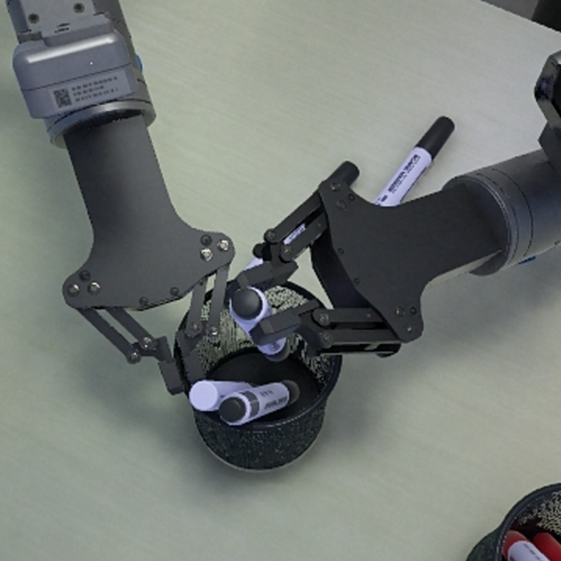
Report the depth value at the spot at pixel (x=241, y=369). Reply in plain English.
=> Its depth is about 53.8 cm.
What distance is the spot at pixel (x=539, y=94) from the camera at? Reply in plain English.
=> About 35.3 cm.
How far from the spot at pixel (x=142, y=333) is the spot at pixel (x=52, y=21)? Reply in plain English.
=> Around 15.5 cm.
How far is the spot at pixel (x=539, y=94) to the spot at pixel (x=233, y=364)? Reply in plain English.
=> I get 27.5 cm.
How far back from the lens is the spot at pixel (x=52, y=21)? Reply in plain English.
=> It's about 38.0 cm away.
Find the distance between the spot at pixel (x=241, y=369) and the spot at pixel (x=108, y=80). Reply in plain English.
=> Around 27.1 cm.
